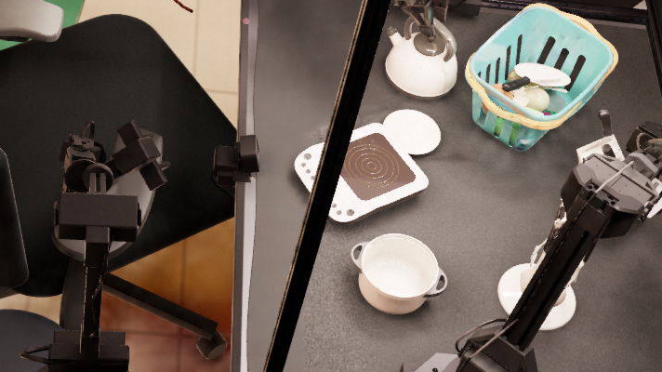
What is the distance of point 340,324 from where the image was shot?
2171mm

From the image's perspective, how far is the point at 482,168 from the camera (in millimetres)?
2414

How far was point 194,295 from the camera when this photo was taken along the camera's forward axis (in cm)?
308.4

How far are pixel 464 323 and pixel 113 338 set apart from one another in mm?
566

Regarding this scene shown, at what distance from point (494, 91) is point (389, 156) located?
198mm

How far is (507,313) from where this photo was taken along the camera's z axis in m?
2.235

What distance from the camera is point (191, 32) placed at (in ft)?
11.710

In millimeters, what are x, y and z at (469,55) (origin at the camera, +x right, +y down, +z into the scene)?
(243, -230, 2579)

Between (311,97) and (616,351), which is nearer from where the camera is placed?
(616,351)

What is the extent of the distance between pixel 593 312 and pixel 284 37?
714 mm

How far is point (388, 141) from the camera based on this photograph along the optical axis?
2.370 metres

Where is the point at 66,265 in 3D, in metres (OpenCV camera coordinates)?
(-0.436, 0.131, 2.423)

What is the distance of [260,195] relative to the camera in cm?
230.0

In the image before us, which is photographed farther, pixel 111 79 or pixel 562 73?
pixel 111 79

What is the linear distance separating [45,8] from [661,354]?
3.973 ft

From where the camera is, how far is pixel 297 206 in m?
2.298

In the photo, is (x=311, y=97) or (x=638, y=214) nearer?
(x=638, y=214)
